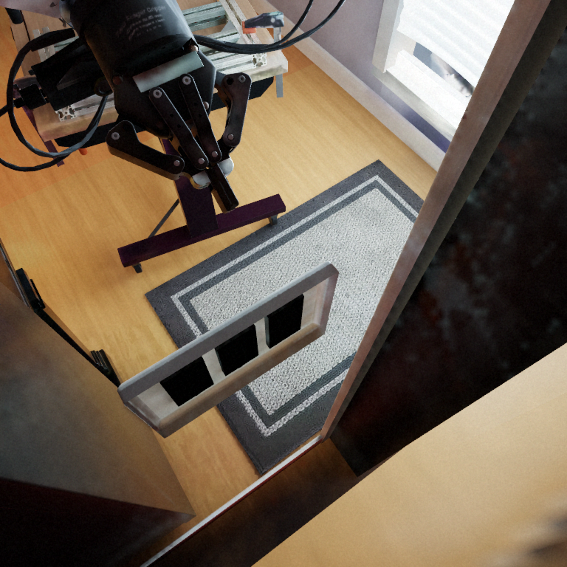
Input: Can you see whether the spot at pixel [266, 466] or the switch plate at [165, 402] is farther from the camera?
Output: The spot at pixel [266, 466]
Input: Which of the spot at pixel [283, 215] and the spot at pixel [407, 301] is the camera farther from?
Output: The spot at pixel [283, 215]
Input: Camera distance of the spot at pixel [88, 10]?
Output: Approx. 0.33 m
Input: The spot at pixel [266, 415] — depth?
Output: Approx. 1.50 m
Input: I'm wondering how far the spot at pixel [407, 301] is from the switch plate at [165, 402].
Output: Approx. 0.33 m
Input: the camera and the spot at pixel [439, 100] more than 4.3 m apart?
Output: No
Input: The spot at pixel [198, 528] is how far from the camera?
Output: Approx. 1.29 m
